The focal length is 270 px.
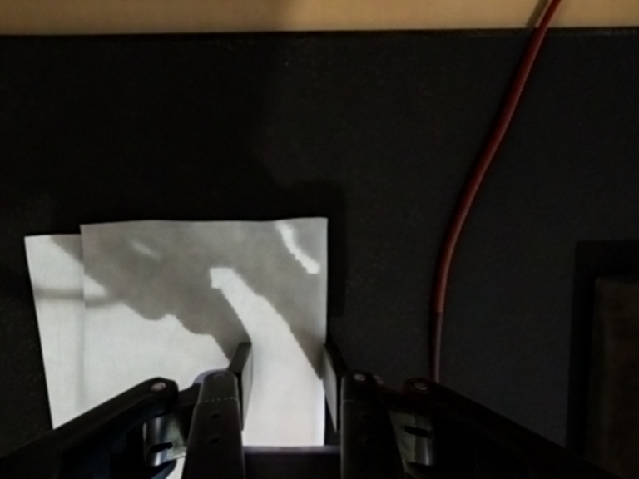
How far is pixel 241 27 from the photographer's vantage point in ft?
0.412

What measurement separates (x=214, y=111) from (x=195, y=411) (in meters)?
0.122

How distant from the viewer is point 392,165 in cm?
13.8

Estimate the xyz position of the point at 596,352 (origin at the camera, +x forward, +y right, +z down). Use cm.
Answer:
(15.5, 13.3, 5.6)

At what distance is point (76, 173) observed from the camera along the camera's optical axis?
11.8cm

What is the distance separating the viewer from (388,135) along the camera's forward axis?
136mm

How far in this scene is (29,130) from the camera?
0.113m

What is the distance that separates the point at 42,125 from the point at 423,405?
0.644 ft

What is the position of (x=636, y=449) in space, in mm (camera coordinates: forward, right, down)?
(143, 138, 94)

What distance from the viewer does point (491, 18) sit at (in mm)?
140

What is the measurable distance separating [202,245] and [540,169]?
0.166 meters

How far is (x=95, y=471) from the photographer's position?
59 mm

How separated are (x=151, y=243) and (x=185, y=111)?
6.5 centimetres

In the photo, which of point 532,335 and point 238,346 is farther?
point 532,335

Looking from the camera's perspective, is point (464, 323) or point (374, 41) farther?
point (464, 323)

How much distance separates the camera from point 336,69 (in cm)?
13.0
